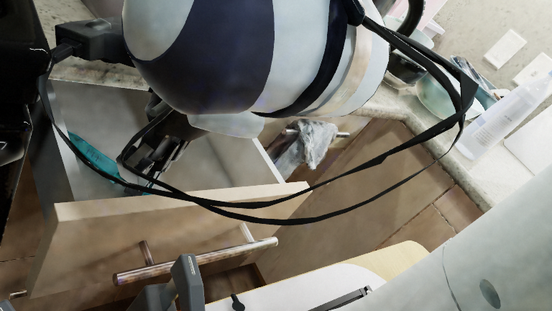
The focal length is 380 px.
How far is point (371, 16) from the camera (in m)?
0.250
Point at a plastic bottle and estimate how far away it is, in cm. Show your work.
Position in the image: (514, 104)
Edges: (495, 102), (515, 126)
Size in the image = √((515 − 495)² + (126 − 102)²) = 31 px
Real size ≈ 6.7 cm
Distance = focal length × real size ÷ size in the image = 380 × 6.7 ÷ 31 = 82.1 cm
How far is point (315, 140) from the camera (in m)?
0.733
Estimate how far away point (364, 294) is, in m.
0.437
